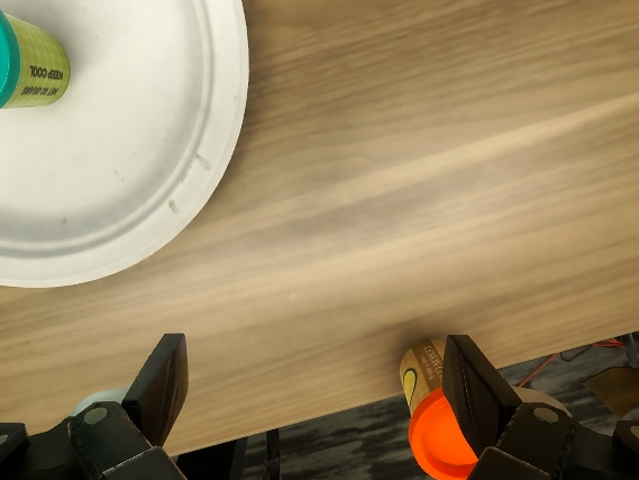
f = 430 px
Operator: Judging from the image, how far is the surface at (341, 329) from the surface at (620, 121)?
A) 0.09 m
B) 0.18 m
C) 0.36 m
D) 0.04 m
Robot: B
Operator: Judging from the image, how far is the surface at (463, 399) from the surface at (436, 188)?
A) 0.27 m
B) 0.06 m
C) 0.12 m
D) 0.60 m
Robot: C
Operator: Judging from the image, how far is the surface at (138, 173) from the surface at (405, 347)?
A) 0.09 m
B) 0.02 m
C) 0.17 m
D) 0.05 m
Robot: C
Operator: How far does the camera sit from the surface at (601, 306)?
A) 0.25 m
B) 0.15 m
Robot: A
